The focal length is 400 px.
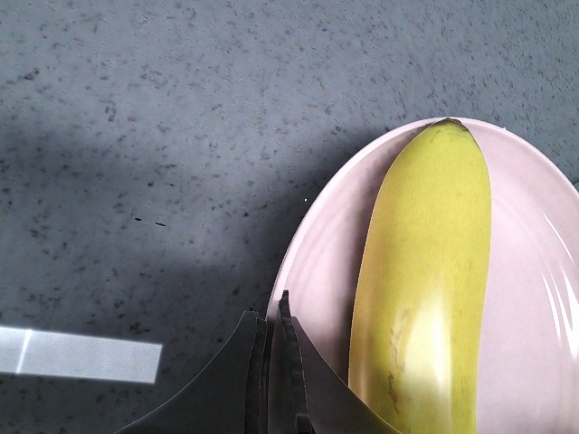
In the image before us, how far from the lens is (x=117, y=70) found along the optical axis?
0.147 m

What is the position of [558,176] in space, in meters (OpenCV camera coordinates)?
(0.119, -0.018, 0.186)

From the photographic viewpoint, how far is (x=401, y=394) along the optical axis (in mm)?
117

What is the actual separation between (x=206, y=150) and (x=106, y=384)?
0.092 metres

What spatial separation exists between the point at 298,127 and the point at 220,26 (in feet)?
0.176

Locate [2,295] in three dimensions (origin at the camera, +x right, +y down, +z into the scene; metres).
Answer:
(-0.090, 0.025, 0.123)

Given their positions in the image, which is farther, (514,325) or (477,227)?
(514,325)

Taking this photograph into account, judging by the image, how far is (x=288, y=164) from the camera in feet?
0.584

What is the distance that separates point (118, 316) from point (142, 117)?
7.3cm

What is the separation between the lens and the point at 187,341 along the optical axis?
149 millimetres

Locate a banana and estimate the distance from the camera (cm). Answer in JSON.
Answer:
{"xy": [415, 341], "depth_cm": 11.9}

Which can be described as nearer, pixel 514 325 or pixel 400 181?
pixel 400 181

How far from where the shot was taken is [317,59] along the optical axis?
192 millimetres

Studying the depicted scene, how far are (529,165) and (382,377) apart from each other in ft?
0.407

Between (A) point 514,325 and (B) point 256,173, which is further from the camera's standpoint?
(A) point 514,325

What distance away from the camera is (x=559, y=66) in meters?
0.292

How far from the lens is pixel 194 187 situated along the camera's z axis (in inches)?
6.15

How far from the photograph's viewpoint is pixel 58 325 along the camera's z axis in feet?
0.424
